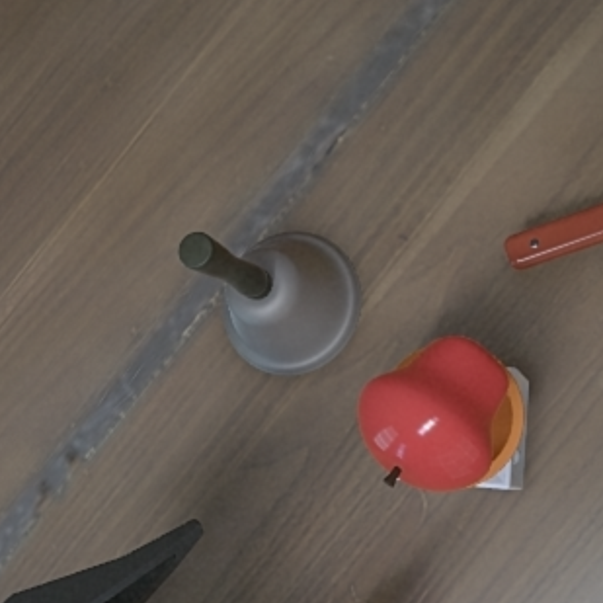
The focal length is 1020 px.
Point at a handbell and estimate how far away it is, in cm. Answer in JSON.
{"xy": [289, 326], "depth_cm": 50.6}
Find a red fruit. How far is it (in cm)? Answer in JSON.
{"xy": [436, 402], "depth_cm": 37.9}
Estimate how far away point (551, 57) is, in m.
0.529
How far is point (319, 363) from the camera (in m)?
0.532
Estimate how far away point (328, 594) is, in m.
0.515
